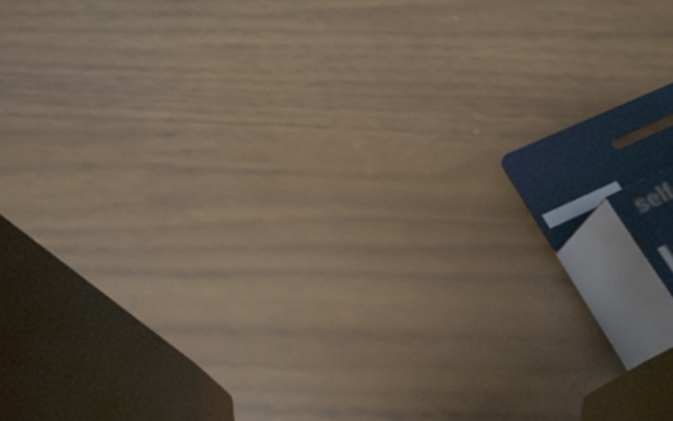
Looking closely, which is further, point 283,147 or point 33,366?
point 283,147

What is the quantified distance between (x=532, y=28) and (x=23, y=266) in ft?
0.590

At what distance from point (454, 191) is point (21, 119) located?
0.395 ft

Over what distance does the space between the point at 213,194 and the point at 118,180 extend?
0.084 ft

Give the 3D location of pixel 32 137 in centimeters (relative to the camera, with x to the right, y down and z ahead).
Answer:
(-8.3, -2.0, 17.9)

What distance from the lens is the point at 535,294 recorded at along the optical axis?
0.157m

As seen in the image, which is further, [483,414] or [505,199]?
[505,199]

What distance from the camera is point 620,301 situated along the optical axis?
0.137m

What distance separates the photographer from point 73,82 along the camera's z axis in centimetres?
18.5

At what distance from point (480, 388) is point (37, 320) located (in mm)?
127

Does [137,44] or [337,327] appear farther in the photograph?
[137,44]

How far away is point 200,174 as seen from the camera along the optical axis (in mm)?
172

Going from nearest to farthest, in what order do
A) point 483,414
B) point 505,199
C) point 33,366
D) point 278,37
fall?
point 33,366 < point 483,414 < point 505,199 < point 278,37

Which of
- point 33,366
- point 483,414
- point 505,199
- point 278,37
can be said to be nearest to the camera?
point 33,366

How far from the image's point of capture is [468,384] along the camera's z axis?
0.488ft

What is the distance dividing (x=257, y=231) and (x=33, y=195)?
0.060 m

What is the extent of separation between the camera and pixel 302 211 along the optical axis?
0.549ft

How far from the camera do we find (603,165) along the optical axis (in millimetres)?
167

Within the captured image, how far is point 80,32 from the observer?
19.2 cm

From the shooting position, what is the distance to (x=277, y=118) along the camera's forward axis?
179 millimetres

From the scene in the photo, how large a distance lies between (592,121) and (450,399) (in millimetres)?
85

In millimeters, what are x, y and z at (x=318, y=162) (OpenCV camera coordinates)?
(-5, -13, 173)

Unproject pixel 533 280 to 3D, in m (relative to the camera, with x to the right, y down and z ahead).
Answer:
(0.049, 0.017, 0.158)
